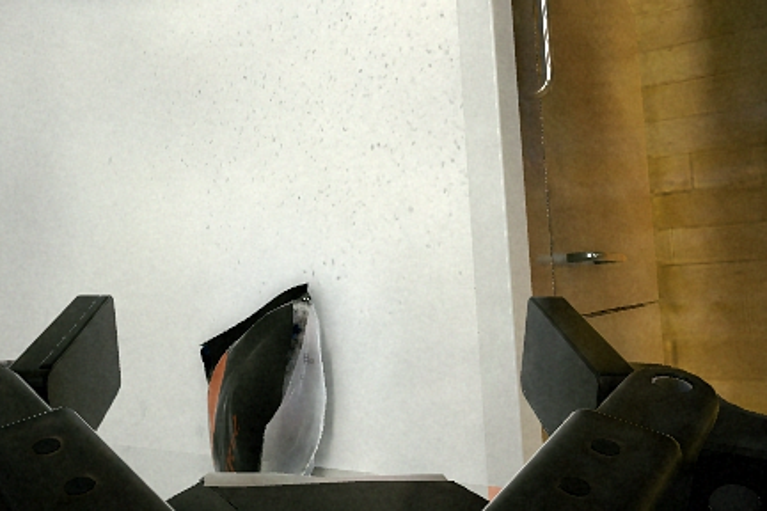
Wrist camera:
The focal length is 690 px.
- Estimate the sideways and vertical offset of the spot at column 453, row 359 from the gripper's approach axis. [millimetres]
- right 78 mm / down 108 mm
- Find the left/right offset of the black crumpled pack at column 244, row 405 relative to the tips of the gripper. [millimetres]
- left 40 mm
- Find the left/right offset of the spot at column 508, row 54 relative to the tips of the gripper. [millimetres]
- right 112 mm
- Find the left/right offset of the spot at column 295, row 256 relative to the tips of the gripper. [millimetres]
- left 12 mm
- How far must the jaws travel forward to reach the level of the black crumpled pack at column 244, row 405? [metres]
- 0.200 m
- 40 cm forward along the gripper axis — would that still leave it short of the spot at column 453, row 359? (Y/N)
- N
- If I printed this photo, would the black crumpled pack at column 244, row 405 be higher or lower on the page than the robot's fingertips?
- lower
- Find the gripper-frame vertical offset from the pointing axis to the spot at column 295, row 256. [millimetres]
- down 72 mm
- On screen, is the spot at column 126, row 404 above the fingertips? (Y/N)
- N
